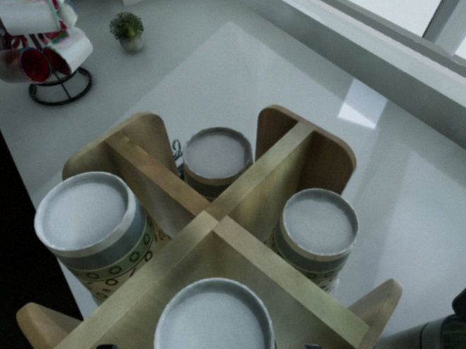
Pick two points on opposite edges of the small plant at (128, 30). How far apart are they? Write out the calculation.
Actual size ≈ 10.7 cm
Edge pixels: (117, 39), (141, 21)
Size in the image = sqrt((141 - 117)^2 + (39 - 21)^2) = 30 px
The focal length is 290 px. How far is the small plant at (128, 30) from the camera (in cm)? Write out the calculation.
Depth = focal length * actual size / size in the image = 290 * 10.7 / 30 = 103.4 cm
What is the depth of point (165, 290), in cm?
17.8
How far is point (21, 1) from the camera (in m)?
0.698
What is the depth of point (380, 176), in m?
0.775
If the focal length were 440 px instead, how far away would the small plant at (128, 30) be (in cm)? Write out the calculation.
Depth = focal length * actual size / size in the image = 440 * 10.7 / 30 = 156.9 cm
